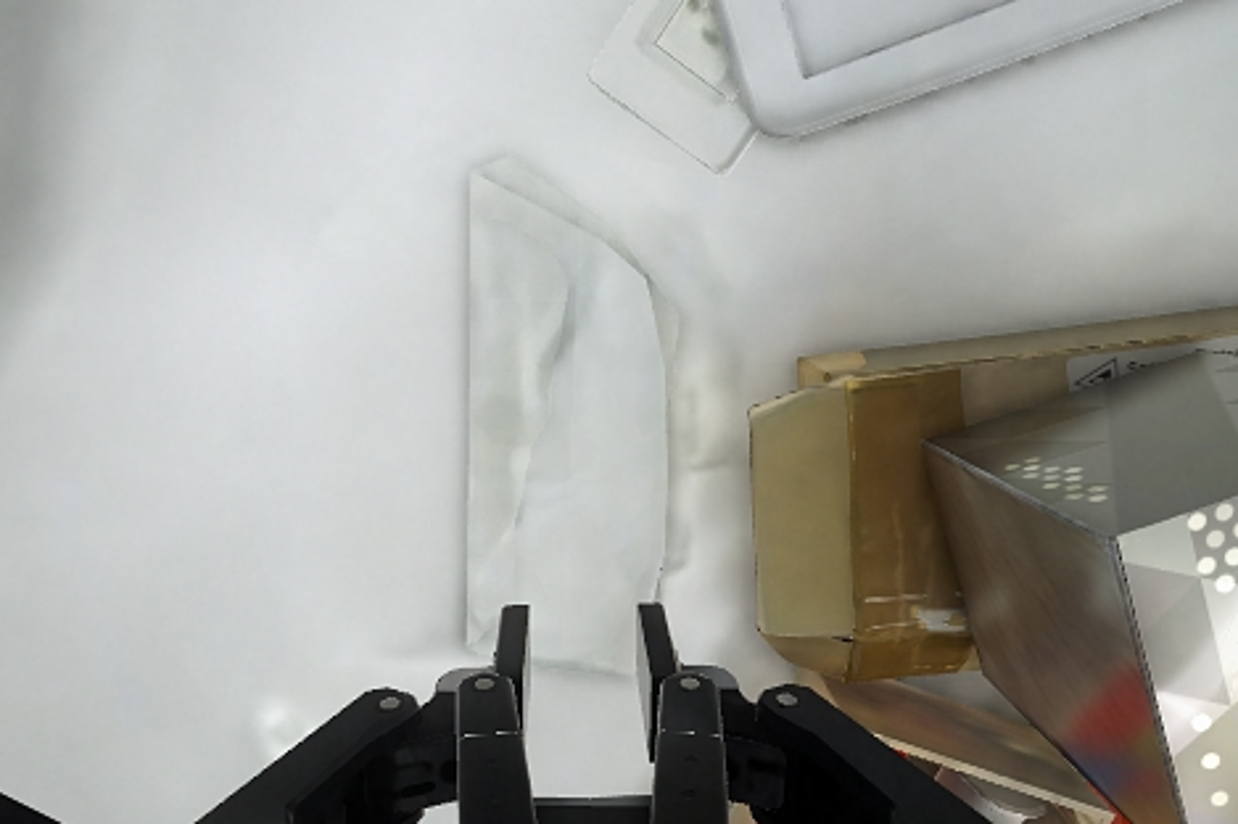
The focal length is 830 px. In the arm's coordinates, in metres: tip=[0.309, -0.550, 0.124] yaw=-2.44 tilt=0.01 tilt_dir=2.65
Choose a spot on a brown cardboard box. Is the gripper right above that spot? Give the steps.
Brown cardboard box: pixel (872, 487)
Spot straight below the gripper: (578, 452)
Error right in the image ≈ 0.120 m
Error up in the image ≈ -0.002 m
Image right, in the arm's axes = (cos(yaw), sin(yaw)) = (cos(-2.44), sin(-2.44)) = (-0.764, -0.645)
Image up, in the arm's axes = (-sin(yaw), cos(yaw)) = (0.645, -0.764)
Move = error right × image right + error up × image up = 0.120 × (-0.764, -0.645) + (-0.002) × (0.645, -0.764) = (-0.093, -0.076) m
Goal = tip + move = (0.309, -0.550) + (-0.093, -0.076) = (0.216, -0.626) m
Length of the move = √((-0.093)² + (-0.076)²) = 0.120 m
Lined up (within 0.02 m)? 0.120 ≥ 0.02, so no
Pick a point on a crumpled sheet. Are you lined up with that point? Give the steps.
Crumpled sheet: pixel (605, 471)
Spot straight below the gripper: (578, 452)
Error right in the image ≈ 0.013 m
Error up in the image ≈ -0.010 m
Image right, in the arm's axes = (cos(yaw), sin(yaw)) = (cos(-2.44), sin(-2.44)) = (-0.764, -0.645)
Image up, in the arm's axes = (-sin(yaw), cos(yaw)) = (0.645, -0.764)
Move = error right × image right + error up × image up = 0.013 × (-0.764, -0.645) + (-0.010) × (0.645, -0.764) = (-0.016, -0.001) m
Goal = tip + move = (0.309, -0.550) + (-0.016, -0.001) = (0.293, -0.551) m
Length of the move = √((-0.016)² + (-0.001)²) = 0.016 m
Lined up (within 0.02 m)? 0.016 < 0.02, so yes
